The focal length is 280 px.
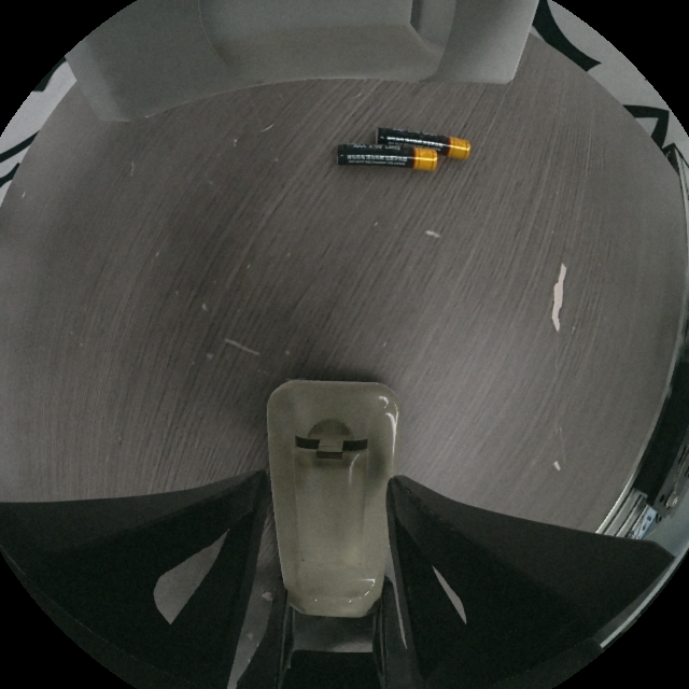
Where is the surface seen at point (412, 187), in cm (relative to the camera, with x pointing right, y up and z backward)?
(3.0, 6.9, -10.7)

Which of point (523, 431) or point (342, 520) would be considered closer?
point (342, 520)

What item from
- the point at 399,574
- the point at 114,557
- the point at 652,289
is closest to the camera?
the point at 114,557

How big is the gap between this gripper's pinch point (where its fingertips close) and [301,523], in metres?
0.019

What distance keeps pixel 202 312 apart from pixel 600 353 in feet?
0.670

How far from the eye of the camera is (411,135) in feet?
0.313

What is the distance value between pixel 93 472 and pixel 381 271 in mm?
214

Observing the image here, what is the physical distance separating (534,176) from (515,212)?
3.3cm

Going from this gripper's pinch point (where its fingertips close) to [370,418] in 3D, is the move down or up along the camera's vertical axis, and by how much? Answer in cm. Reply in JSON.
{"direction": "up", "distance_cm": 2.4}

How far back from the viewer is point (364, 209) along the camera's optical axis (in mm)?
107

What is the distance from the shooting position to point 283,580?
9.9 cm

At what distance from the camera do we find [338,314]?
0.358 ft

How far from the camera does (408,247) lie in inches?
4.24

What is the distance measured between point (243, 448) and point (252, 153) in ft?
0.456

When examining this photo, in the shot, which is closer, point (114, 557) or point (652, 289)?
point (114, 557)

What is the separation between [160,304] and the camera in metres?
0.111

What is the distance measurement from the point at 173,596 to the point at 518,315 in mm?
293

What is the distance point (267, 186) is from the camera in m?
0.108

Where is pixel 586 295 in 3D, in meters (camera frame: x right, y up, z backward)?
(0.128, 0.026, -0.106)

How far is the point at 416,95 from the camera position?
0.342ft

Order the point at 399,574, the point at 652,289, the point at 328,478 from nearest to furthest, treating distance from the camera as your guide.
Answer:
the point at 399,574, the point at 328,478, the point at 652,289

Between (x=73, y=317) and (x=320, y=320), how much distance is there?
158mm

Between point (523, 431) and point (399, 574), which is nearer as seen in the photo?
point (399, 574)

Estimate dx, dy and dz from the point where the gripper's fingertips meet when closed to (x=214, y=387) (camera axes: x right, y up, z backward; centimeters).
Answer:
(-5.1, 3.0, -3.0)

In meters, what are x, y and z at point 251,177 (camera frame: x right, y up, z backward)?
(-0.043, 0.078, -0.108)

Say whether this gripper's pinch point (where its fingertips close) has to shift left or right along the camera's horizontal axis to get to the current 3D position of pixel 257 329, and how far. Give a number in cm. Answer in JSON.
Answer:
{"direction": "left", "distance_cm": 3.0}

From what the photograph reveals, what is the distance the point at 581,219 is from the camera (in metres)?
0.104
